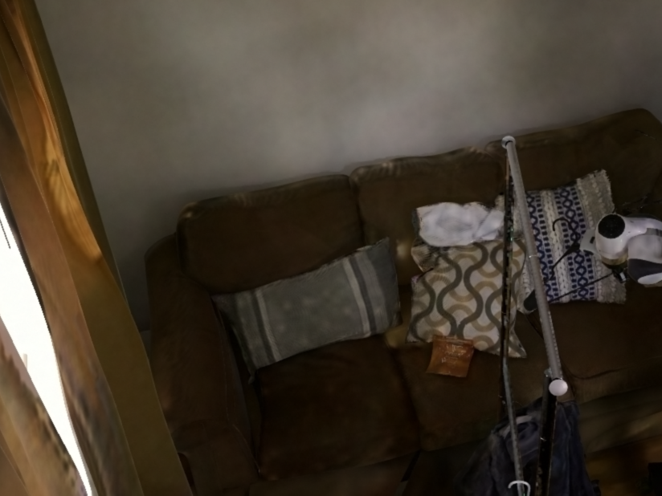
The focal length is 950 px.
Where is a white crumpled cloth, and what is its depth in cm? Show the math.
Location: (438, 225)
Opposite edges: (457, 203), (458, 246)
Apparent span = √((458 − 457)² + (246 − 203)²) = 43 px
Physical span ≈ 15.9 cm
Distance = focal length × physical span ÷ apparent span = 950 × 15.9 ÷ 43 = 351.3 cm
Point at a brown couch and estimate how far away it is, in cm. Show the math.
Location: (341, 419)
Opposite edges: (261, 418), (408, 394)
Apparent span = √((408 − 261)² + (418 − 394)²) = 149 px
Physical span ≈ 50.5 cm
Distance = focal length × physical span ÷ apparent span = 950 × 50.5 ÷ 149 = 322.0 cm
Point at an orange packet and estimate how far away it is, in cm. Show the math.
Location: (451, 362)
Opposite edges: (431, 356), (470, 361)
Apparent span = √((470 − 431)² + (361 − 356)²) = 39 px
Physical span ≈ 13.5 cm
Distance = focal length × physical span ÷ apparent span = 950 × 13.5 ÷ 39 = 328.8 cm
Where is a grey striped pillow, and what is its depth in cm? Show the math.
Location: (267, 330)
Opposite edges: (236, 337), (397, 283)
Apparent span = √((397 − 236)² + (337 − 283)²) = 170 px
Physical span ≈ 60.7 cm
Distance = focal length × physical span ÷ apparent span = 950 × 60.7 ÷ 170 = 339.2 cm
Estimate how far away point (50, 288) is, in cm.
165.4
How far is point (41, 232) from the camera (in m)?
1.618
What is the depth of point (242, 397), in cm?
329.4
